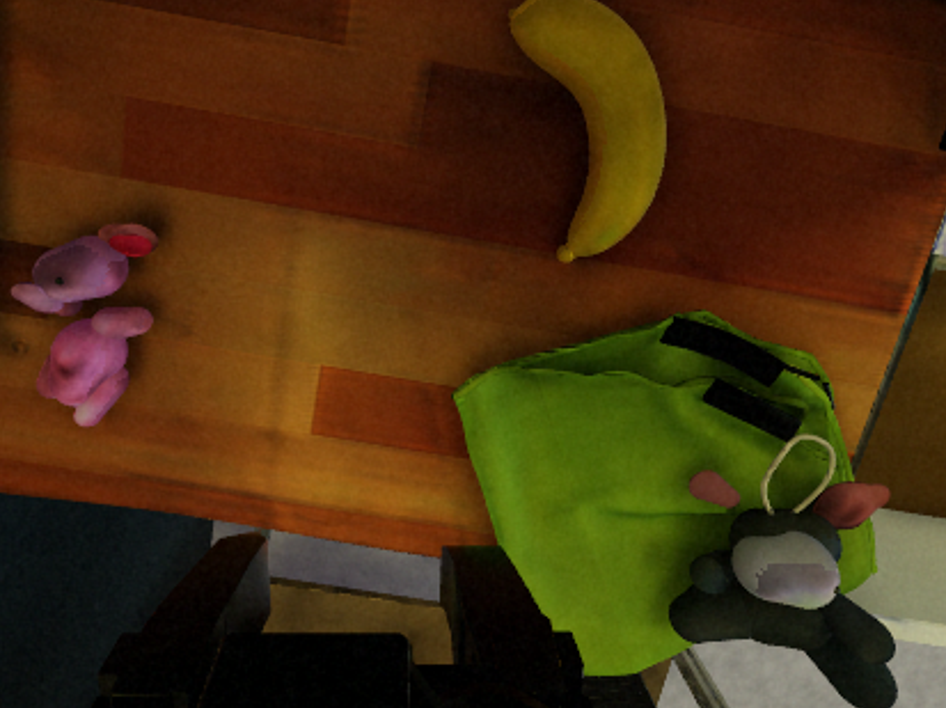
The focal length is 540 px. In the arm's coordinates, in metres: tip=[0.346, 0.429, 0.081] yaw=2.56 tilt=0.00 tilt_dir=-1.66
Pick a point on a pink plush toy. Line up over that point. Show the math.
Pink plush toy: at (90, 372)
Going straight down, the gripper lands at: (371, 439)
Error right in the picture ≈ -0.099 m
Error up in the picture ≈ 0.037 m
Picture right, in the arm's axes = (cos(yaw), sin(yaw)) = (cos(2.56), sin(2.56)) = (-0.836, 0.549)
Picture up, in the arm's axes = (-sin(yaw), cos(yaw)) = (-0.549, -0.836)
Move = error right * picture right + error up * picture up = -0.099 * (-0.836, 0.549) + 0.037 * (-0.549, -0.836) = (0.062, -0.085) m
Goal = tip + move = (0.346, 0.429) + (0.062, -0.085) = (0.408, 0.344) m
Length of the move = sqrt(0.062^2 + (-0.085)^2) = 0.105 m
Lined up to begin with (within 0.02 m)? 0.105 >= 0.02, so no
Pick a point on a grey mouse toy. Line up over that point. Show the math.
Grey mouse toy: at (770, 567)
Going straight down, the gripper lands at: (371, 439)
Error right in the picture ≈ 0.135 m
Error up in the picture ≈ -0.022 m
Picture right, in the arm's axes = (cos(yaw), sin(yaw)) = (cos(2.56), sin(2.56)) = (-0.836, 0.549)
Picture up, in the arm's axes = (-sin(yaw), cos(yaw)) = (-0.549, -0.836)
Move = error right * picture right + error up * picture up = 0.135 * (-0.836, 0.549) + (-0.022) * (-0.549, -0.836) = (-0.101, 0.093) m
Goal = tip + move = (0.346, 0.429) + (-0.101, 0.093) = (0.245, 0.522) m
Length of the move = sqrt((-0.101)^2 + 0.093^2) = 0.137 m
Lined up to begin with (within 0.02 m)? 0.137 >= 0.02, so no
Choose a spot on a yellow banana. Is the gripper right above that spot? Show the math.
Yellow banana: at (624, 79)
Going straight down, the gripper lands at: (371, 439)
Error right in the picture ≈ 0.079 m
Error up in the picture ≈ 0.135 m
Picture right, in the arm's axes = (cos(yaw), sin(yaw)) = (cos(2.56), sin(2.56)) = (-0.836, 0.549)
Picture up, in the arm's axes = (-sin(yaw), cos(yaw)) = (-0.549, -0.836)
Move = error right * picture right + error up * picture up = 0.079 * (-0.836, 0.549) + 0.135 * (-0.549, -0.836) = (-0.140, -0.069) m
Goal = tip + move = (0.346, 0.429) + (-0.140, -0.069) = (0.206, 0.360) m
Length of the move = sqrt((-0.140)^2 + (-0.069)^2) = 0.156 m
Lined up (within 0.02 m)? 0.156 >= 0.02, so no
